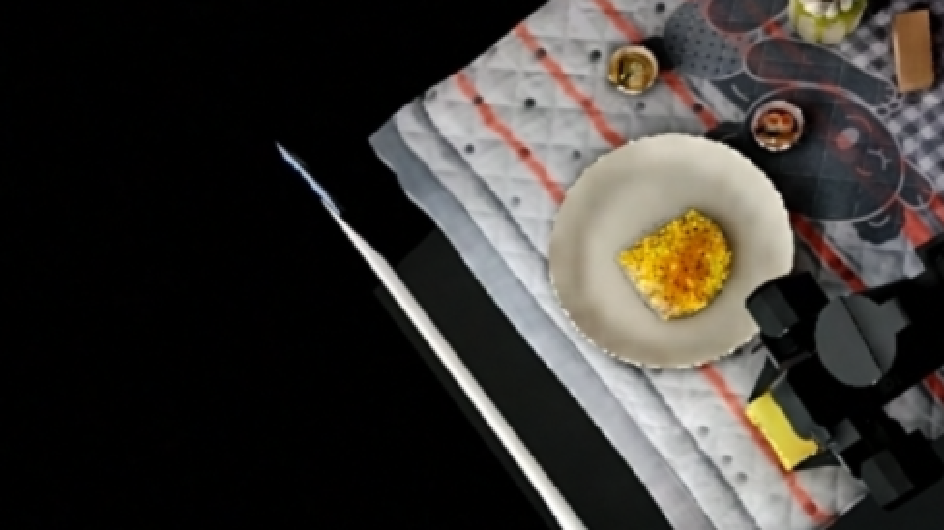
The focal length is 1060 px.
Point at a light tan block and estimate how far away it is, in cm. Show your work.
Pixel: (910, 53)
Edge pixels: (909, 12), (916, 88)
Span in pixels = sqrt((916 - 909)^2 + (88 - 12)^2) = 76 px
Real span: about 6.7 cm
Depth = focal length * real span / span in pixels = 1060 * 6.7 / 76 = 93.4 cm
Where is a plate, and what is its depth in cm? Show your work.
Pixel: (585, 240)
Edge pixels: (612, 355), (724, 145)
Span in pixels = sqrt((724 - 612)^2 + (355 - 145)^2) = 238 px
Real span: about 20.0 cm
Depth = focal length * real span / span in pixels = 1060 * 20.0 / 238 = 89.1 cm
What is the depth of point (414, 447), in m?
0.813
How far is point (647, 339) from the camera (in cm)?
88.2
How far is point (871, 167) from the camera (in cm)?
88.9
